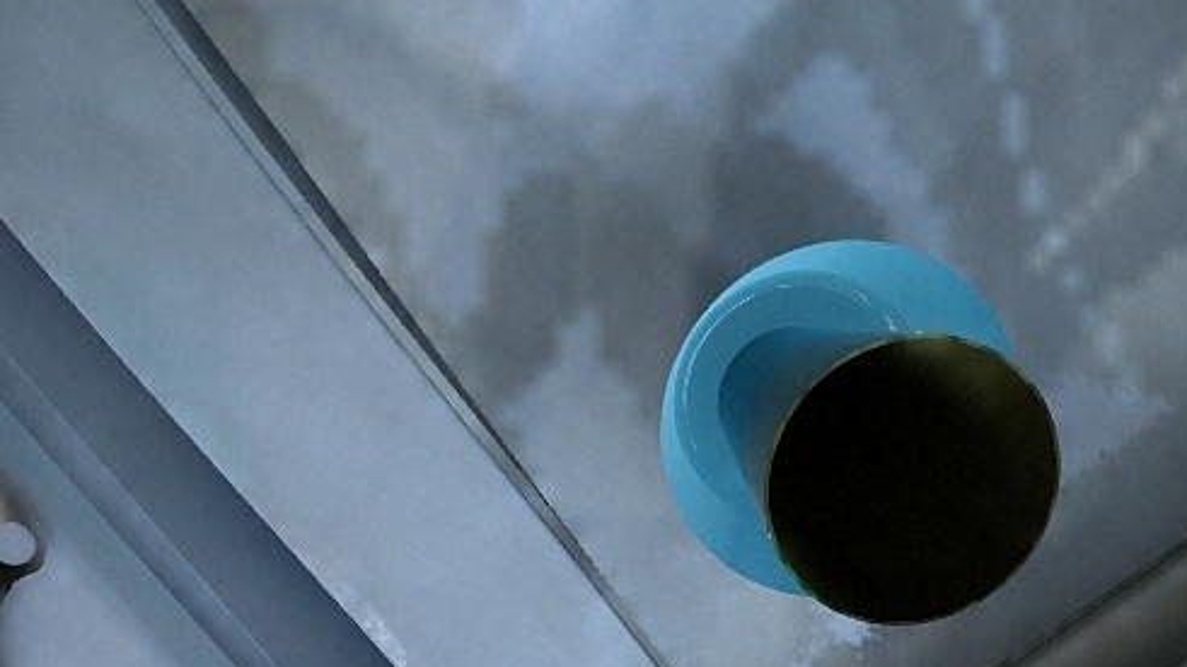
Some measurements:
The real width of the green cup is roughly 7.9 cm.
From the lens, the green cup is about 22.1 cm away.
